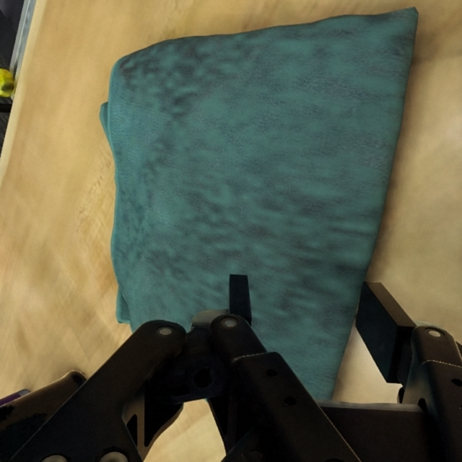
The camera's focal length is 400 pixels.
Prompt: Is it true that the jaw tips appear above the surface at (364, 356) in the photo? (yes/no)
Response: Yes.

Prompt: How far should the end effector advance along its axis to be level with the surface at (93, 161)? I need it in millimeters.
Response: 182 mm in the pointing direction.

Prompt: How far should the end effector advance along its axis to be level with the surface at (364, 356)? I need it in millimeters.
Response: 20 mm in the pointing direction.

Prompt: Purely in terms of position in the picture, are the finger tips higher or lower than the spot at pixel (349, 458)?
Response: The finger tips are higher in the picture.

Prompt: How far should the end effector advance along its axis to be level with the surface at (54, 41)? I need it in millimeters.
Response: 221 mm in the pointing direction.

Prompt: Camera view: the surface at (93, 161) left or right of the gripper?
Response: It's left for the surface at (93, 161).

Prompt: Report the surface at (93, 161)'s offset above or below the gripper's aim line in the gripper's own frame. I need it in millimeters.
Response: It's 35 mm up in the gripper's frame.

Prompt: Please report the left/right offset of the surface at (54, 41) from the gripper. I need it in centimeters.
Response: About 17.7 cm to the left, I think.

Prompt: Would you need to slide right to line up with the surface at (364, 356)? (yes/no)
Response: yes

